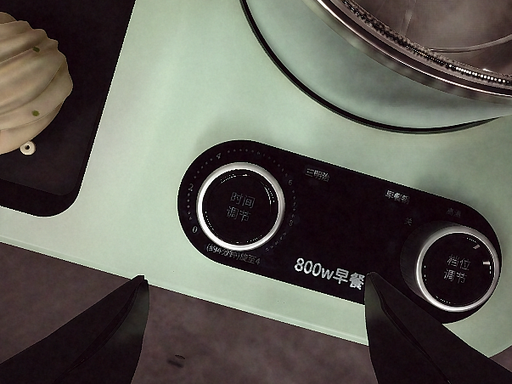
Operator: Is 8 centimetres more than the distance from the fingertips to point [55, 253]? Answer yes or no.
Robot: No.
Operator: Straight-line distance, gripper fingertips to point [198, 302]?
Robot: 13.4 centimetres.
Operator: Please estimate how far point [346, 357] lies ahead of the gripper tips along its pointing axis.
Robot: 9.5 centimetres.
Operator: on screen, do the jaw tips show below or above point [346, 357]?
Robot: Above.
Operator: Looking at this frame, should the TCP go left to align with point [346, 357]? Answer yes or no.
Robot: No.
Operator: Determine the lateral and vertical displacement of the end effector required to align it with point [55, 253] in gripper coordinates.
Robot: Left 8.3 centimetres, then down 2.5 centimetres.
